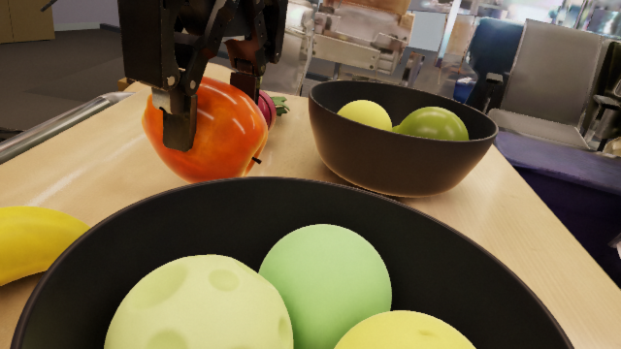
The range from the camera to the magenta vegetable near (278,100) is 489 mm.
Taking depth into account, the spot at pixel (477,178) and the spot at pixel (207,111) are 288 mm apart.
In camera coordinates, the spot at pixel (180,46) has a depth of 244 mm.
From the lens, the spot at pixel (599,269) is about 305 mm away.
